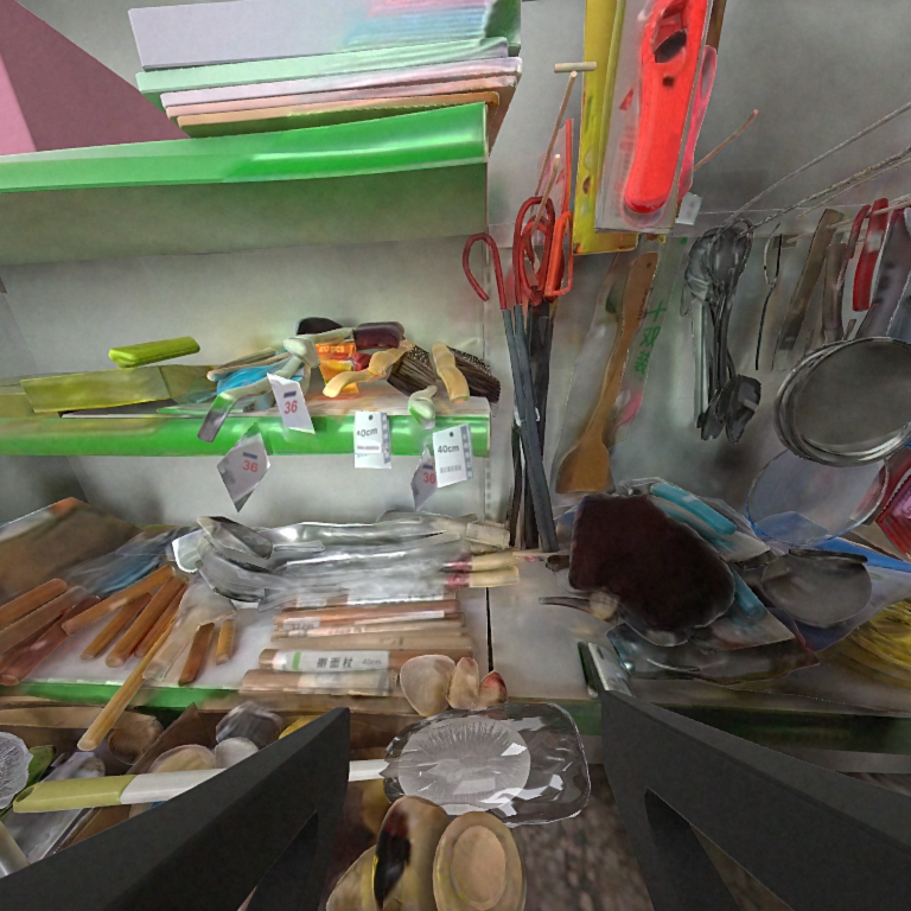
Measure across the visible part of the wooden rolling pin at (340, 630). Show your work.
True span ≈ 29.8 cm
Edge pixels: (270, 637), (466, 618)
Span in the image = √((466 - 270)² + (637 - 618)²) = 197 px
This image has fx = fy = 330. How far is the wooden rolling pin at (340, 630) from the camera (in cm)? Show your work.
Depth = focal length × true span / span in the image = 330 × 29.8 / 197 = 49.9 cm
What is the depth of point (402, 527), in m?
0.568
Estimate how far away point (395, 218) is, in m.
0.445
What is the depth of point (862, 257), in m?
0.398
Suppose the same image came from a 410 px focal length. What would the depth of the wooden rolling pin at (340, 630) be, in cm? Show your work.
Depth = focal length × true span / span in the image = 410 × 29.8 / 197 = 62.0 cm
